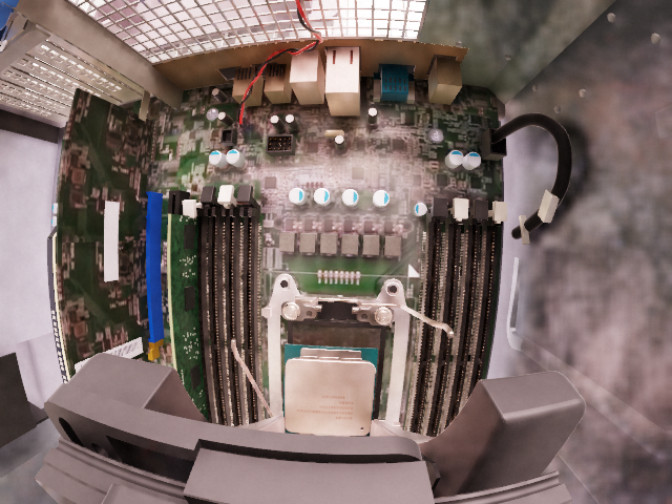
### How much do the fingers need to go left or right to get in line with the fitted memory module?
Left by 73 millimetres.

### Determine the axial distance between the fingertips and the fitted memory module.
Approx. 12 millimetres.

### Does the robot need to move its hand up or down, as its camera sees things, to point at the fitted memory module?
Up.

